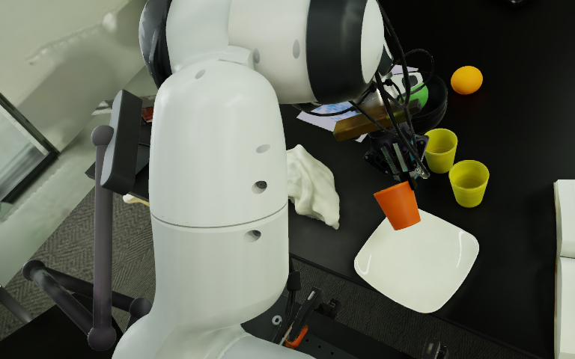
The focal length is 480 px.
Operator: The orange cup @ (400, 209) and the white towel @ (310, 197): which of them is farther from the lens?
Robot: white towel
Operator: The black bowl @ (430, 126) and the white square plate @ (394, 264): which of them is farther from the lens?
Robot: black bowl
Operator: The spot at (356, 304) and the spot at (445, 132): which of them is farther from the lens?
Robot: spot at (356, 304)
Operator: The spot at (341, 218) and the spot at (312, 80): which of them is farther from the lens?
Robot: spot at (341, 218)
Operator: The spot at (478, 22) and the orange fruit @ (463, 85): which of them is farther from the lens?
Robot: spot at (478, 22)
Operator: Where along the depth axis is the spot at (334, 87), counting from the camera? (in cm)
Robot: 37.7
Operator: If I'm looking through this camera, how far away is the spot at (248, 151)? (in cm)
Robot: 33.5
